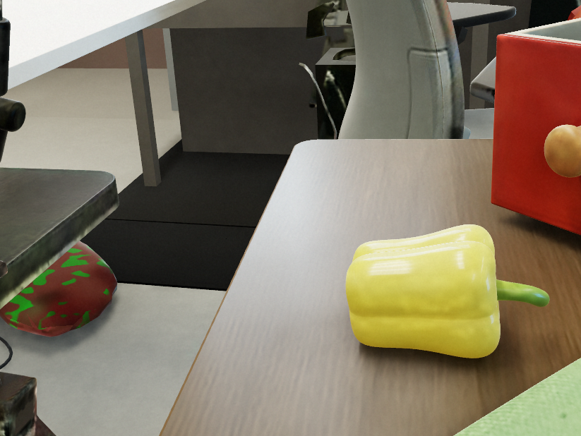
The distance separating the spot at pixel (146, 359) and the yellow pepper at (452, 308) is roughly 1343 millimeters.
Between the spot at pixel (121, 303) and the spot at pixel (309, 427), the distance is 1559 millimeters.
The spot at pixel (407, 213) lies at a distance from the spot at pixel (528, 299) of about 142 millimeters.
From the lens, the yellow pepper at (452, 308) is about 273 millimeters away.
